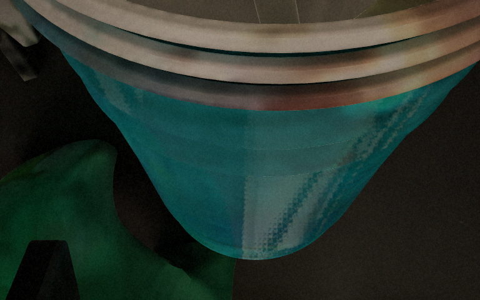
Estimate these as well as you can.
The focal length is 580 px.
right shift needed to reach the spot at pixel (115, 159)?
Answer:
No
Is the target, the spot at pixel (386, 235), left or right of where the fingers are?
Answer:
Right
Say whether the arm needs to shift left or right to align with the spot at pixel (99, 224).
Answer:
Left
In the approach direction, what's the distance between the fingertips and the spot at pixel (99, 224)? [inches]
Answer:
3.2 inches
